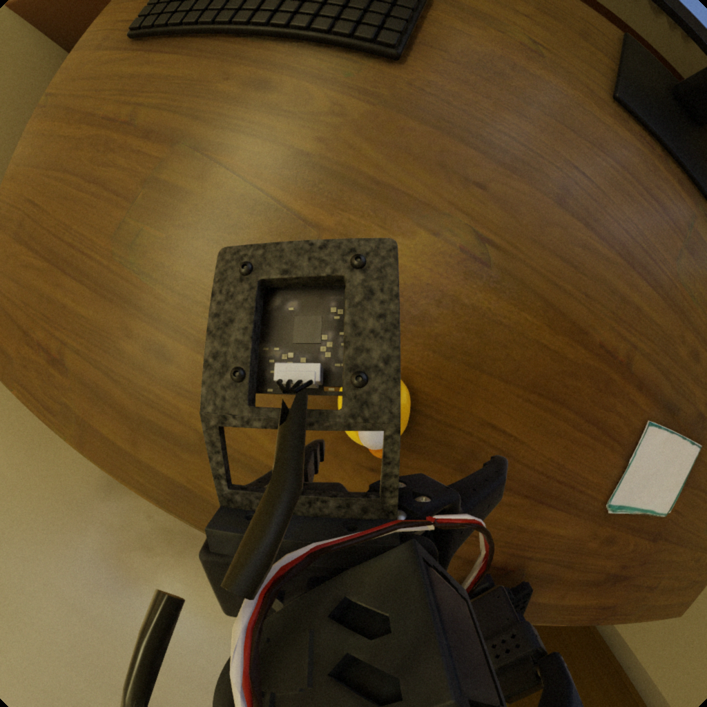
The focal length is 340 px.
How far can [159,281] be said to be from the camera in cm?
23.4

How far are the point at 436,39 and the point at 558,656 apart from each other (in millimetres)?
491

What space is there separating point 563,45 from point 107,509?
1.175 m

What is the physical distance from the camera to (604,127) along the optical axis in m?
0.209

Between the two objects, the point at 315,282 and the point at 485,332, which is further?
the point at 485,332

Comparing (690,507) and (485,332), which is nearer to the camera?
(485,332)

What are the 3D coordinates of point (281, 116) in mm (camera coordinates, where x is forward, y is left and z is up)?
(214, 56, 183)

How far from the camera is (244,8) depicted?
178mm

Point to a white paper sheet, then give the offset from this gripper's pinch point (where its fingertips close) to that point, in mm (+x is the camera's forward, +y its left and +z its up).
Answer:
(663, 454), offset (82, -347, -66)

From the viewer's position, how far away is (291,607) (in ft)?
0.203

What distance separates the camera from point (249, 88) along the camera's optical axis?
0.687 feet

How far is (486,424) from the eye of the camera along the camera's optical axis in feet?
0.822

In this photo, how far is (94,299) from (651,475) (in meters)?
0.588

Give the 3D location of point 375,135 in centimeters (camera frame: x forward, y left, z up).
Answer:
(21.7, -1.7, 16.2)

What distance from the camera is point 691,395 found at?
24.9 centimetres

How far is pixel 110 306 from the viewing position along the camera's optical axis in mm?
236

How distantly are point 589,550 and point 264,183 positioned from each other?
487 millimetres

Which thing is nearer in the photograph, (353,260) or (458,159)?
(353,260)
